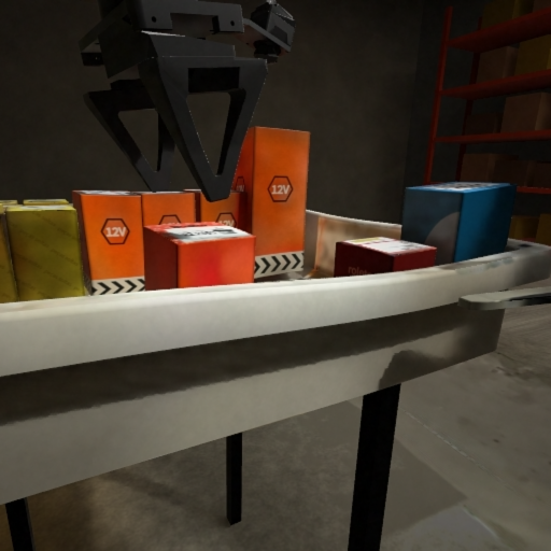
**Which of the yellow box @ [53, 251] and pixel [324, 349] is the camera farther from?**
The yellow box @ [53, 251].

**What's the z-distance of pixel [197, 323] from the camera, in m?**
0.178 m.

**So how far is pixel [66, 437] from the yellow box @ [53, 251], in m?**
0.227 m.

**closer one? pixel [505, 184] / pixel [271, 306]**
Pixel [271, 306].

**Less than 0.14 m between the lens and pixel [66, 437]? (Y/N)**
N.

**How far away does pixel [166, 450] sit from the point where this was shot, in m?**
0.203 m.

